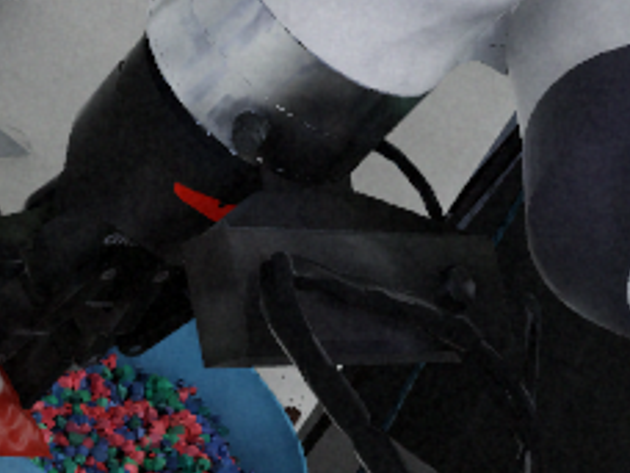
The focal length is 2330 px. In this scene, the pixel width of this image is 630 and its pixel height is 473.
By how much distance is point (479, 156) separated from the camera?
61.11 inches

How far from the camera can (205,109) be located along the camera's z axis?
732 mm

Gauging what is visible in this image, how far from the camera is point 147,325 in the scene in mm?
863

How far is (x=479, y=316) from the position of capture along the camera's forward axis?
780 millimetres

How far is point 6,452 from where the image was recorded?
0.852m

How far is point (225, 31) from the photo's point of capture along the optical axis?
722 millimetres

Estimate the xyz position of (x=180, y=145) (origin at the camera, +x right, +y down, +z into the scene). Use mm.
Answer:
(-43, -29, 748)

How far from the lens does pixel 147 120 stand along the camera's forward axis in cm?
75.3

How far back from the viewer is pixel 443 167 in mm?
1505

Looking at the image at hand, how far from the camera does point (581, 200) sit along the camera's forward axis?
26.29 inches
